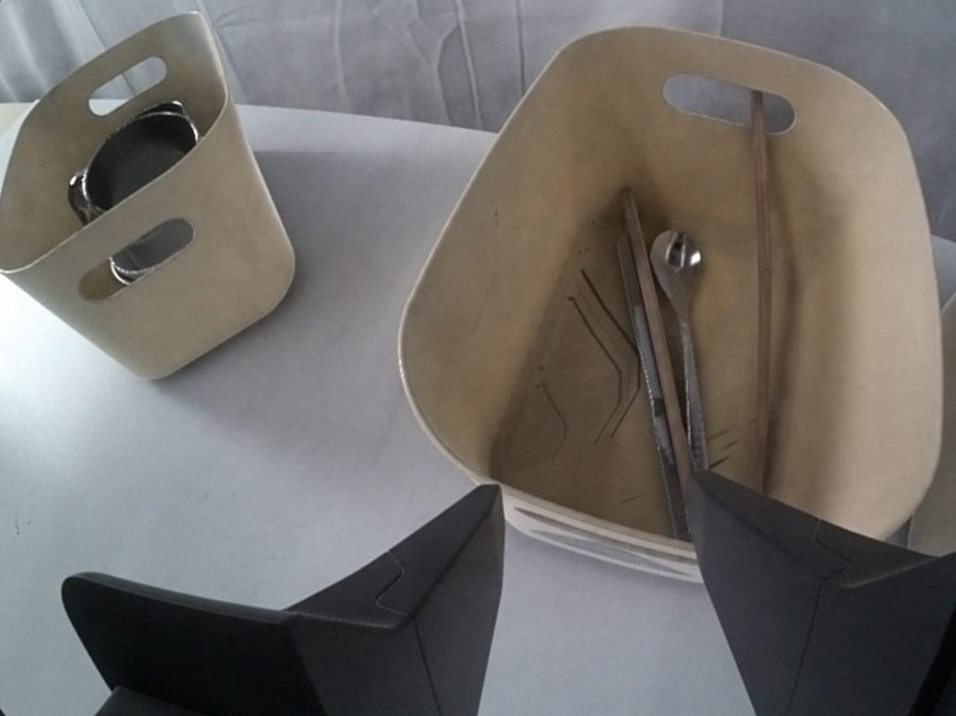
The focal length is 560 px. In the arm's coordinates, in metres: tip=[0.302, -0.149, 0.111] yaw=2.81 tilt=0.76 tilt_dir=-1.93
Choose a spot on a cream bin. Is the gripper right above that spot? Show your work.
Cream bin: pixel (209, 302)
Where the gripper would land: (577, 580)
Gap right in the image ≈ -0.214 m
Gap up in the image ≈ 0.148 m
Image right, in the arm's axes = (cos(yaw), sin(yaw)) = (cos(2.81), sin(2.81)) = (-0.946, 0.326)
Image up, in the arm's axes = (-sin(yaw), cos(yaw)) = (-0.326, -0.946)
Move = gap right * image right + gap up * image up = -0.214 * (-0.946, 0.326) + 0.148 * (-0.326, -0.946) = (0.154, -0.210) m
Target = tip + move = (0.302, -0.149) + (0.154, -0.210) = (0.456, -0.359) m
Distance to move = sqrt(0.154^2 + (-0.210)^2) = 0.260 m
Lined up (within 0.02 m)? 0.260 >= 0.02, so no
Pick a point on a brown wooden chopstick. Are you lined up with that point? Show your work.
Brown wooden chopstick: pixel (764, 303)
Where the gripper would land: (577, 580)
Gap right in the image ≈ 0.105 m
Gap up in the image ≈ 0.122 m
Image right, in the arm's axes = (cos(yaw), sin(yaw)) = (cos(2.81), sin(2.81)) = (-0.946, 0.326)
Image up, in the arm's axes = (-sin(yaw), cos(yaw)) = (-0.326, -0.946)
Move = gap right * image right + gap up * image up = 0.105 * (-0.946, 0.326) + 0.122 * (-0.326, -0.946) = (-0.139, -0.081) m
Target = tip + move = (0.302, -0.149) + (-0.139, -0.081) = (0.163, -0.230) m
Distance to move = sqrt((-0.139)^2 + (-0.081)^2) = 0.161 m
Lined up (within 0.02 m)? 0.161 >= 0.02, so no
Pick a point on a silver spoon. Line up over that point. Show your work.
Silver spoon: pixel (677, 256)
Where the gripper would land: (577, 580)
Gap right in the image ≈ 0.078 m
Gap up in the image ≈ 0.193 m
Image right, in the arm's axes = (cos(yaw), sin(yaw)) = (cos(2.81), sin(2.81)) = (-0.946, 0.326)
Image up, in the arm's axes = (-sin(yaw), cos(yaw)) = (-0.326, -0.946)
Move = gap right * image right + gap up * image up = 0.078 * (-0.946, 0.326) + 0.193 * (-0.326, -0.946) = (-0.137, -0.157) m
Target = tip + move = (0.302, -0.149) + (-0.137, -0.157) = (0.165, -0.306) m
Distance to move = sqrt((-0.137)^2 + (-0.157)^2) = 0.208 m
Lined up to begin with (within 0.02 m)? 0.208 >= 0.02, so no
